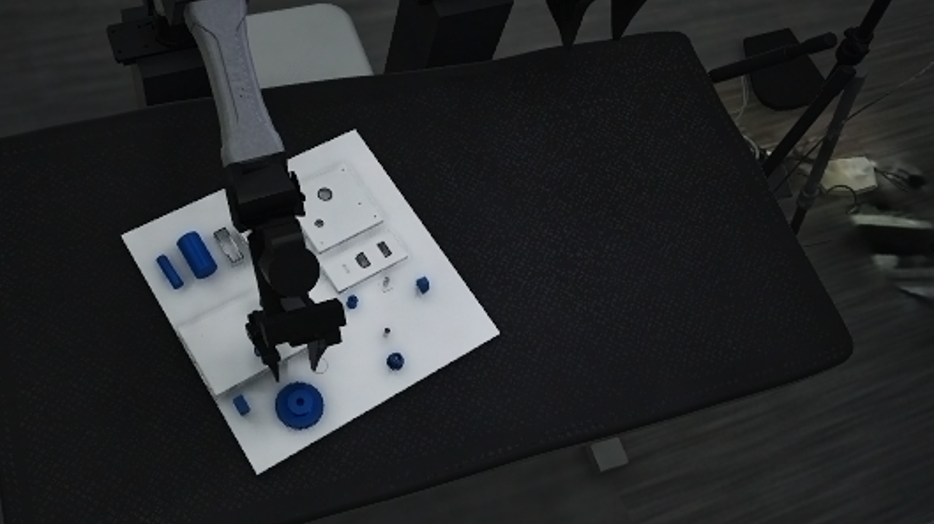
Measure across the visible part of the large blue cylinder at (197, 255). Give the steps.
Real size ≈ 6.3 cm
Endpoints: (185, 234), (208, 274)
Apparent size = sqrt((208 - 185)^2 + (274 - 234)^2) = 46 px
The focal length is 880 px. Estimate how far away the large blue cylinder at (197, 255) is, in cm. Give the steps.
Distance = focal length * real size / apparent size = 880 * 6.3 / 46 = 120.5 cm
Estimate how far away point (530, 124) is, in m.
1.395
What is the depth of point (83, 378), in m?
1.126
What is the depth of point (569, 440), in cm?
116.8
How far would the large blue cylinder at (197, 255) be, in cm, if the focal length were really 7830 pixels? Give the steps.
Distance = focal length * real size / apparent size = 7830 * 6.3 / 46 = 1072.4 cm
